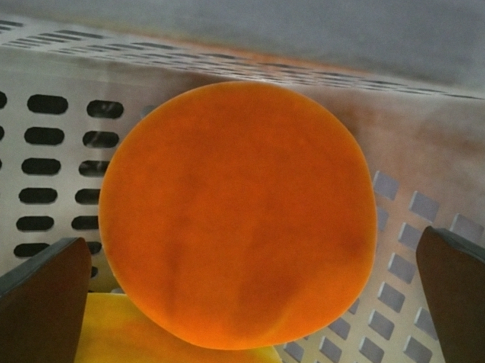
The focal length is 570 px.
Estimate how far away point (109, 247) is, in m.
0.143
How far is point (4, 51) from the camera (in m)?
0.145
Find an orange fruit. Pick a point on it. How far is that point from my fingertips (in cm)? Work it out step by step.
Where the fingertips would meet: pixel (255, 226), depth ≈ 14.2 cm
Orange fruit: pixel (236, 174), depth ≈ 12.7 cm
Forward = object depth − fingertip depth = 12.7 − 14.2 = -1.5 cm
Right of the fingertips ≈ -0.4 cm
Down from the fingertips ≈ -1.3 cm
Straight-line distance = √(forward² + right² + down²) = √((-1.5)² + (-0.4)² + (-1.3)²) = 2.0 cm
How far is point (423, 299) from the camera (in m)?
0.167
